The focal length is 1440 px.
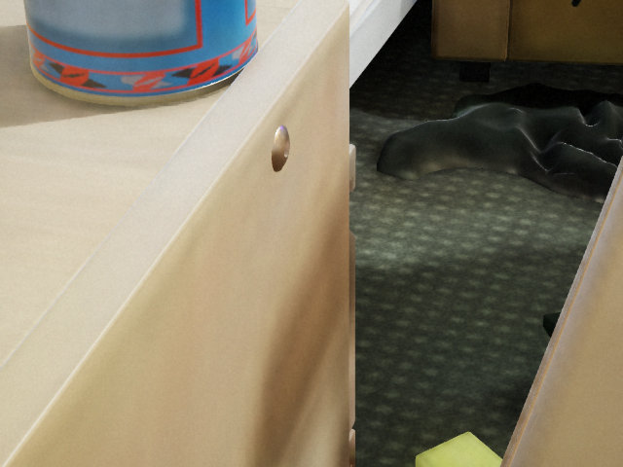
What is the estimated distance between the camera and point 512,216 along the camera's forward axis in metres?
1.792

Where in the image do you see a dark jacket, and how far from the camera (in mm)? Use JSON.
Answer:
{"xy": [583, 132], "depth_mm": 1911}

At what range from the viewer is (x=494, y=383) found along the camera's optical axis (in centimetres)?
150.7

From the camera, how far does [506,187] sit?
1.854 metres

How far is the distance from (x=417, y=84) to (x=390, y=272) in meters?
0.505

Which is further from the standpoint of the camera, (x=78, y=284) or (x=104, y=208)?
(x=104, y=208)

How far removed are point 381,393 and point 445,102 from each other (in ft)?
2.223

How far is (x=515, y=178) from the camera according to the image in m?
1.872

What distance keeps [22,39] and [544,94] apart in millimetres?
1575

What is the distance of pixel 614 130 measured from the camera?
1917mm

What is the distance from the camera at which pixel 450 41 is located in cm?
191.7

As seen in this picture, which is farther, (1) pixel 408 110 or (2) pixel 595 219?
(1) pixel 408 110

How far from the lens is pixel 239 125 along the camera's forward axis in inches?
16.62

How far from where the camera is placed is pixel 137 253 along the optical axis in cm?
36.4

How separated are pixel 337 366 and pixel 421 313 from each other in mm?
1058

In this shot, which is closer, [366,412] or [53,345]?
[53,345]

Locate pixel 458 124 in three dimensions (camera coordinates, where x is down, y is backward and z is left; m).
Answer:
(-0.146, -1.920, -0.197)

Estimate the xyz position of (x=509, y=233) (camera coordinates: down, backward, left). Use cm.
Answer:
(-0.1, -175.9, -24.2)
